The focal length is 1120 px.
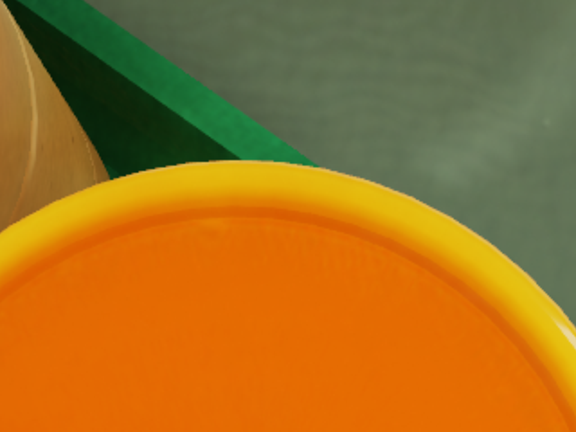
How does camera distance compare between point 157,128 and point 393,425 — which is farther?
point 157,128

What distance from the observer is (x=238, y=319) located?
9.8cm

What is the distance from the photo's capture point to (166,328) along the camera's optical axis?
0.322ft

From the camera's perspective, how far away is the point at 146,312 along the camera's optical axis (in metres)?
0.099

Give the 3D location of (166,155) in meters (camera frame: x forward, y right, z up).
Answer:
(0.234, -0.025, 0.012)

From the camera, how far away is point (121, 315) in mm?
99

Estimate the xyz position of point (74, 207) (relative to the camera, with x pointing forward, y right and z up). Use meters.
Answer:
(0.100, -0.019, 0.001)

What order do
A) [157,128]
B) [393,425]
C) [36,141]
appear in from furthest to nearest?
1. [157,128]
2. [36,141]
3. [393,425]

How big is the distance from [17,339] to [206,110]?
130mm

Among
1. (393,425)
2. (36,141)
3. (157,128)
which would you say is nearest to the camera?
(393,425)

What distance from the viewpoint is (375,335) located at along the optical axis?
97 millimetres

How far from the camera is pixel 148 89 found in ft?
0.740

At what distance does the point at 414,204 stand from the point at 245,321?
0.018m

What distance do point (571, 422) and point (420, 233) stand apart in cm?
2.1

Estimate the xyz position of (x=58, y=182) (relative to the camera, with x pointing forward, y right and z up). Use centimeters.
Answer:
(17.4, -3.5, 0.5)

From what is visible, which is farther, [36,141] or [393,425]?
[36,141]

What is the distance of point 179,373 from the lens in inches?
3.82

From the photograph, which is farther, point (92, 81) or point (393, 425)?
point (92, 81)

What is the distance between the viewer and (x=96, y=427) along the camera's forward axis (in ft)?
0.316

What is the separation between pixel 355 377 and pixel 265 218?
1.6 centimetres

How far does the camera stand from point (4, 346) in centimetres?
9.9
